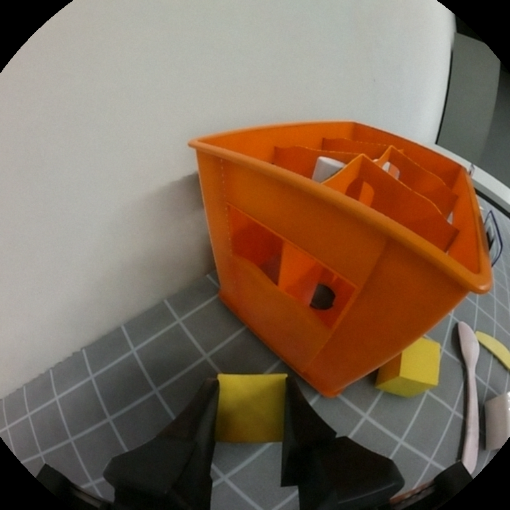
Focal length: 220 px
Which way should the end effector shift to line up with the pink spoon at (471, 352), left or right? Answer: Right
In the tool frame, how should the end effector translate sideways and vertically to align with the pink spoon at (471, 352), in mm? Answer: 203 millimeters right; 25 millimeters down
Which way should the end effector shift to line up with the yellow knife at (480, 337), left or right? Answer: Right
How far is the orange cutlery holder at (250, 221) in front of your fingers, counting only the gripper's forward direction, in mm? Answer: 82 millimeters
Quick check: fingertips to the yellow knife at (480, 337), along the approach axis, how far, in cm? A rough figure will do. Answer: 3 centimeters
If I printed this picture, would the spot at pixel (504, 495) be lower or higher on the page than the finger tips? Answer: Lower
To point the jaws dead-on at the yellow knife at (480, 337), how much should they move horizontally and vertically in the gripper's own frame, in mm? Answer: 242 millimeters right; 24 millimeters down
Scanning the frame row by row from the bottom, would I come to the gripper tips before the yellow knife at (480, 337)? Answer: Yes
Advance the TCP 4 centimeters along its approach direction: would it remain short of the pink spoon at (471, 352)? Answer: No
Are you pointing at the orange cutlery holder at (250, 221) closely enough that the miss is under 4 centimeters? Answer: No
